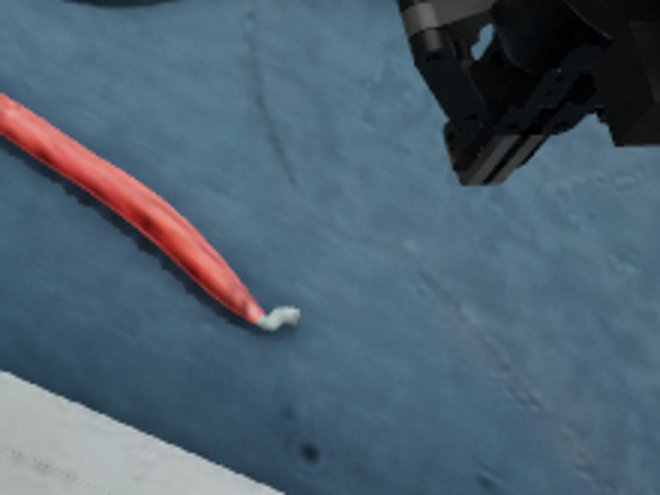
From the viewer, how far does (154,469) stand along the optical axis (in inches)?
40.59

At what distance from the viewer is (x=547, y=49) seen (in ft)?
2.984

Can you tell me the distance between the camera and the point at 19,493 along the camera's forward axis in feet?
3.304

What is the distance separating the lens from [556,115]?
950mm

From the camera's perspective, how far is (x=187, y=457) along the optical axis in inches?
40.87

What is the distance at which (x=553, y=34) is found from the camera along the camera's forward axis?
901 millimetres
